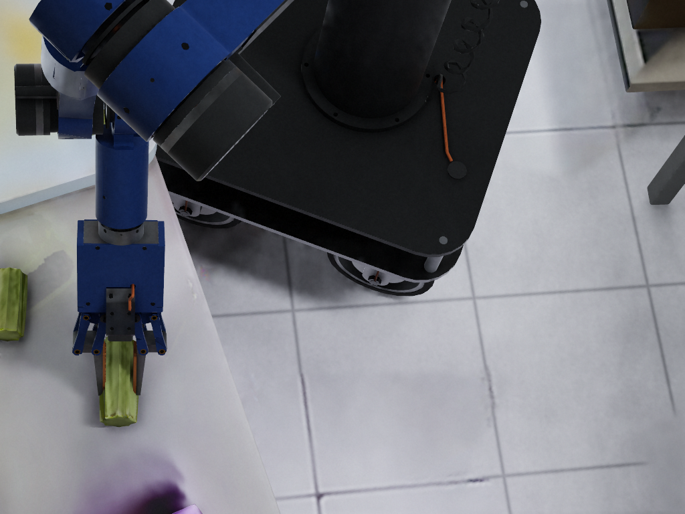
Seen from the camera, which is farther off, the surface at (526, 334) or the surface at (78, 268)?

the surface at (526, 334)

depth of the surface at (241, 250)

2.64 meters

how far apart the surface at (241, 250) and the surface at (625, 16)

0.79 meters

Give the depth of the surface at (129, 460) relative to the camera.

1.61 meters

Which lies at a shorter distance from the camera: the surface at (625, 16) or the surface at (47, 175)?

the surface at (47, 175)

